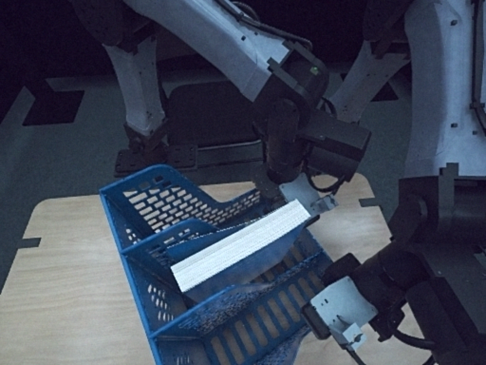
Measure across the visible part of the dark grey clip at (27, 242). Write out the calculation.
True size: about 5.0 cm
Edges: (16, 245), (40, 240)
Size in pixels = sqrt((40 - 16)^2 + (245 - 240)^2) = 25 px
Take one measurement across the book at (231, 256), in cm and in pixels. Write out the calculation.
True size: about 16.9 cm
Edges: (175, 278), (300, 231)
Size in pixels = sqrt((300 - 175)^2 + (278 - 231)^2) = 134 px
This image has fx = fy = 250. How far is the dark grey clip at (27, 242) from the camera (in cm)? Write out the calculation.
Depth = focal length * true size / size in pixels = 250 * 5.0 / 25 = 50.0 cm
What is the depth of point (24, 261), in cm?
51.4
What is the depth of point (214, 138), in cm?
90.7
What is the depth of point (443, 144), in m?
0.22
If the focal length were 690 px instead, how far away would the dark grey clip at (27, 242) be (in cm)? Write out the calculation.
Depth = focal length * true size / size in pixels = 690 * 5.0 / 25 = 138.0 cm
